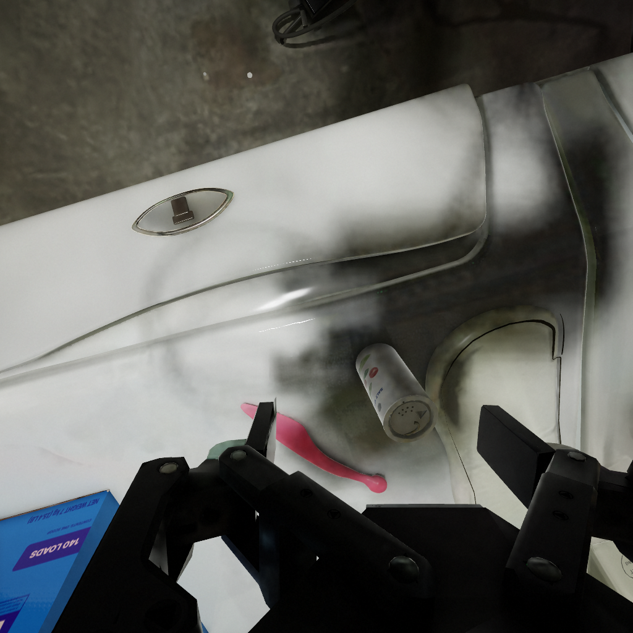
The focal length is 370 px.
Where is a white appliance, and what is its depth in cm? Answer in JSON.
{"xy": [358, 166], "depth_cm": 33.3}
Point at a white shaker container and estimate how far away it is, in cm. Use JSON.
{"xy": [399, 383], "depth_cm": 28.2}
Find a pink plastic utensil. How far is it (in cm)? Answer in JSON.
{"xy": [306, 449], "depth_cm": 37.3}
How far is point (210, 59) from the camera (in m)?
1.00
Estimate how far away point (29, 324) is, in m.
0.33
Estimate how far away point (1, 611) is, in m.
0.29
